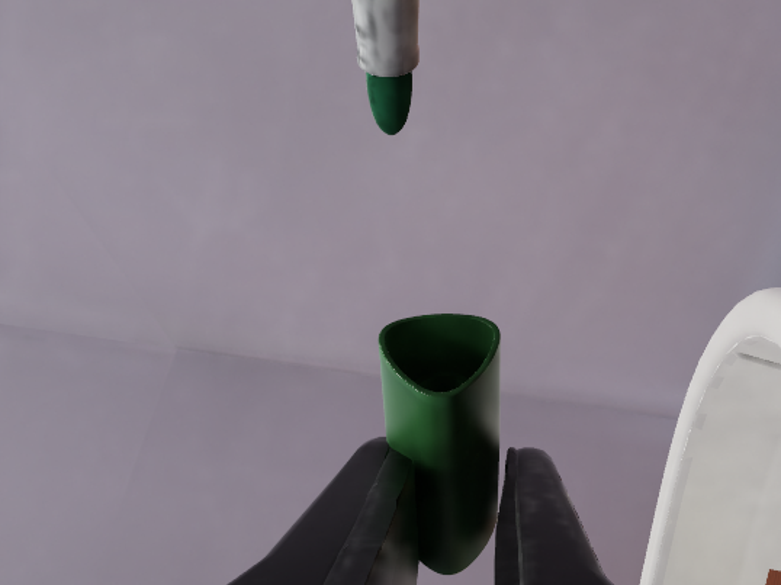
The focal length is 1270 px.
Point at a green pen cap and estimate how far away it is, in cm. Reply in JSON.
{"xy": [453, 524], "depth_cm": 14.0}
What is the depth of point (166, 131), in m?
0.828
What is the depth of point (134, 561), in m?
0.792
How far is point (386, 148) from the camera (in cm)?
83.4
